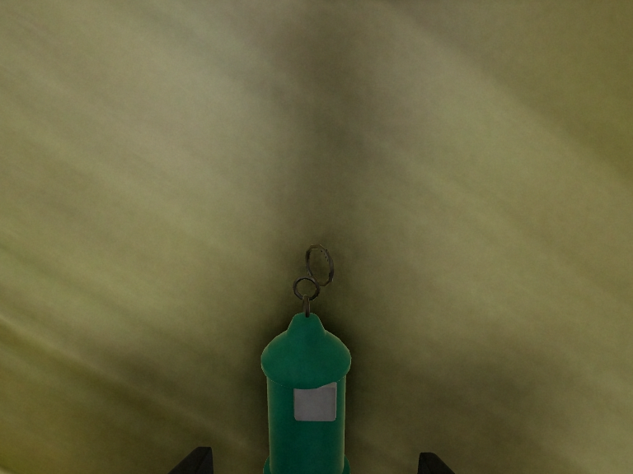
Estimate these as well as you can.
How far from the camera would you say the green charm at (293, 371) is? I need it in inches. ~3.6 in
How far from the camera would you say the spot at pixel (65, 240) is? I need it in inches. ~4.1 in
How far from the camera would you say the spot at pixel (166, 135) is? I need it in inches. ~3.8 in
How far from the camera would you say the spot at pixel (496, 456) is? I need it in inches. ~4.7 in
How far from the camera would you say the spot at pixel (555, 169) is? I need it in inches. ~3.8 in
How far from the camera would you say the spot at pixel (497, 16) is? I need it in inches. ~3.5 in
